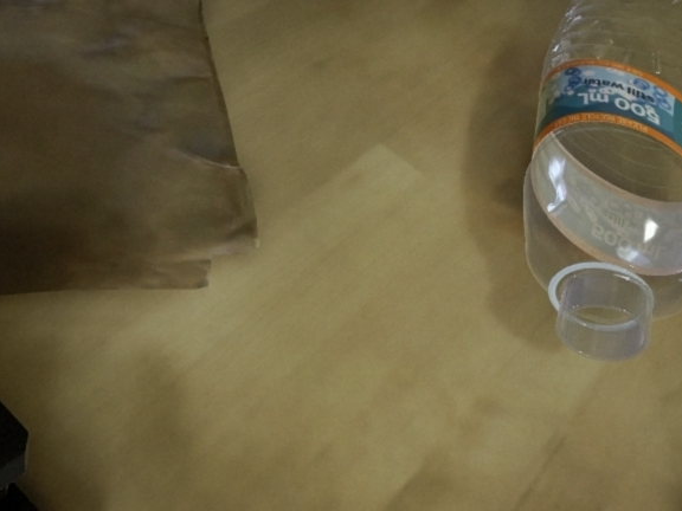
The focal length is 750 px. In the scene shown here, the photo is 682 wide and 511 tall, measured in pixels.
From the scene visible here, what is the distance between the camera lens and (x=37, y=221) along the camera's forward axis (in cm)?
24.4

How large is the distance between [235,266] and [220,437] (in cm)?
6.1

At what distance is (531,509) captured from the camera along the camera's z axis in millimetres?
217

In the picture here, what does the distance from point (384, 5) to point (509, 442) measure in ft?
0.737

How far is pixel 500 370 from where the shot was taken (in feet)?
0.803

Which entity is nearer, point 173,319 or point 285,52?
point 173,319

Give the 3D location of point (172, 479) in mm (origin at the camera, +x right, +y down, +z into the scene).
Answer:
(-46, 61, 202)

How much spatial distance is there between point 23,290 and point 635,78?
0.216 m

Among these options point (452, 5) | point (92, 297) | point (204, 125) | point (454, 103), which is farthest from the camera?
point (452, 5)

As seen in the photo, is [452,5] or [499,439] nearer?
[499,439]

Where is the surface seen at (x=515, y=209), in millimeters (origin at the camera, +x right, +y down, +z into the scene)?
(67, -18, 292)

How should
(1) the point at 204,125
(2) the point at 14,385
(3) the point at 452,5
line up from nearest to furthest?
1. (2) the point at 14,385
2. (1) the point at 204,125
3. (3) the point at 452,5

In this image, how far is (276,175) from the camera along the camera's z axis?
27.9 centimetres

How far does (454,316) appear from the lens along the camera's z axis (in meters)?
0.255

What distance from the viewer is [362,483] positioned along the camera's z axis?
21.2 cm

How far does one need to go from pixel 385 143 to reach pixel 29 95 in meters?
0.138

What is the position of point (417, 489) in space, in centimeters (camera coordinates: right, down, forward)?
(2.2, 6.7, 21.4)

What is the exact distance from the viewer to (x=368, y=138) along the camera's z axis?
0.301 meters

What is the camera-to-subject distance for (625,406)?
24.6 centimetres

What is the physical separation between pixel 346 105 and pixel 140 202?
10.1 centimetres

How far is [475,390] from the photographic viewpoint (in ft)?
0.781

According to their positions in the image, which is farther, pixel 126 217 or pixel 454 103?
pixel 454 103

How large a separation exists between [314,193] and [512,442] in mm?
112
